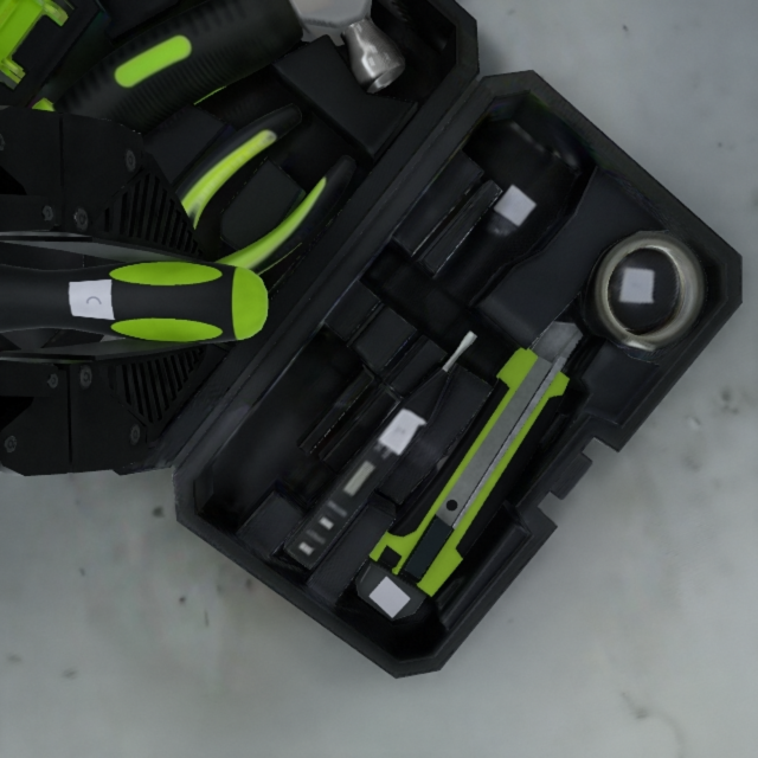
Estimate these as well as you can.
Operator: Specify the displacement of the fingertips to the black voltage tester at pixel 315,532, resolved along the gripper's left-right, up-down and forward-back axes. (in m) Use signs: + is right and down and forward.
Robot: [0.035, 0.102, 0.066]
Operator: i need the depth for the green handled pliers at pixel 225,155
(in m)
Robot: 0.265
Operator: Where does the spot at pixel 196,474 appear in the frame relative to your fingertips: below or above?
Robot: below
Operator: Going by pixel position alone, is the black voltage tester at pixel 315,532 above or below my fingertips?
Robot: below
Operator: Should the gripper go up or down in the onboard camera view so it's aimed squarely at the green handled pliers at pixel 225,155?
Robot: up
